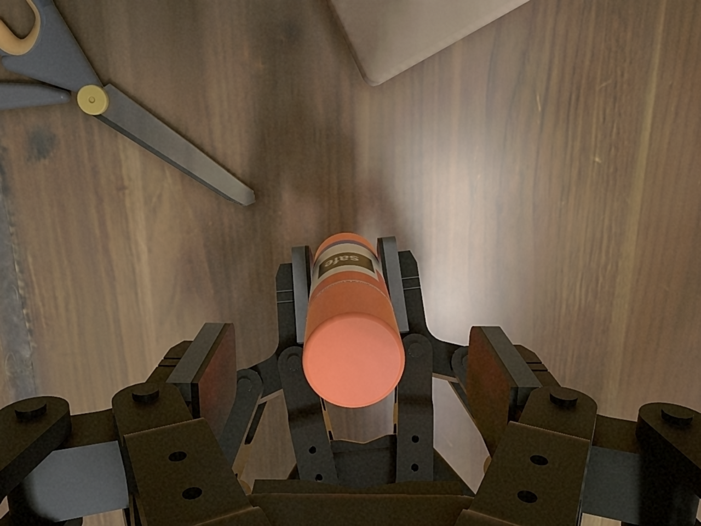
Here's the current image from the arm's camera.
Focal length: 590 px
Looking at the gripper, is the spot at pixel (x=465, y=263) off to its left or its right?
right
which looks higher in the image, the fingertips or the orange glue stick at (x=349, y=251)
the orange glue stick at (x=349, y=251)
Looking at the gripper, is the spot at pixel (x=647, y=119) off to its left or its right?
right
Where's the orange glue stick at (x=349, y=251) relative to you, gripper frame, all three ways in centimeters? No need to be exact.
left by 0 centimetres, up by 1 centimetre and forward by 6 centimetres
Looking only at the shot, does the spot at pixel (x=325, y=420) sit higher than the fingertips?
no
